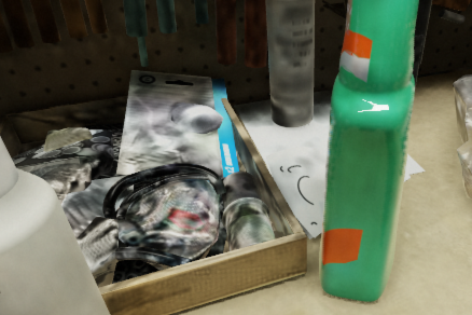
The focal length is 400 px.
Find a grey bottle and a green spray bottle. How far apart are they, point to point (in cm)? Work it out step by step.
Grey bottle: at (294, 28), depth ≈ 40.5 cm
Green spray bottle: at (350, 245), depth ≈ 25.4 cm
Gap across the image ≈ 19.3 cm
Depth gap = 40.5 − 25.4 = 15.1 cm
Distance = √(gap across the image² + depth gap²) = √(19.3² + 15.1²) = 24.5 cm
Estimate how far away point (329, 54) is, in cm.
53.3
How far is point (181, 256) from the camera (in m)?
0.270
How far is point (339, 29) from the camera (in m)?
0.519
